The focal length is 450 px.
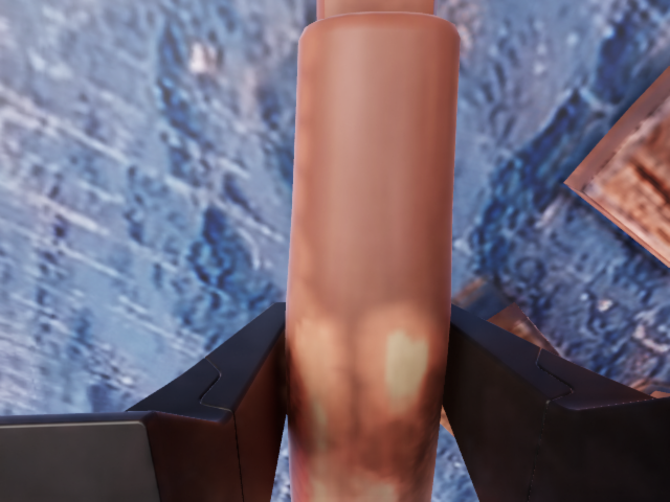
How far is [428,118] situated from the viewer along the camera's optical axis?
6.8 cm

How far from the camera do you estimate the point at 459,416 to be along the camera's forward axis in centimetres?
9.1

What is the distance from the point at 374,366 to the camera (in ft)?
0.251

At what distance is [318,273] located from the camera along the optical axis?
0.075 m

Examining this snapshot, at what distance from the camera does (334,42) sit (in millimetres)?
66

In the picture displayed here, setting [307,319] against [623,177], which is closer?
[307,319]

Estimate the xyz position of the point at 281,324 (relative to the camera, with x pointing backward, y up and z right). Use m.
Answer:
(-0.092, -0.015, -0.011)

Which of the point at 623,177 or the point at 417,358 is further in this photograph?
the point at 623,177

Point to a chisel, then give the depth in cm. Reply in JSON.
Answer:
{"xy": [353, 108], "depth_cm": 6.7}

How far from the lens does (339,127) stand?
0.068m

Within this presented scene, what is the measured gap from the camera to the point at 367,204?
0.229ft

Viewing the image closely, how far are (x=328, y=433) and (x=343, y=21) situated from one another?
69 millimetres

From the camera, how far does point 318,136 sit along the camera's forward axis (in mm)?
70

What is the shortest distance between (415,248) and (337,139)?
0.021 meters

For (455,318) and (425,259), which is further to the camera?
(455,318)

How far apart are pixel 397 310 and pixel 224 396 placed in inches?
1.19

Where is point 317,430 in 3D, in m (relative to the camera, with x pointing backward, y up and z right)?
(-0.083, -0.033, -0.003)
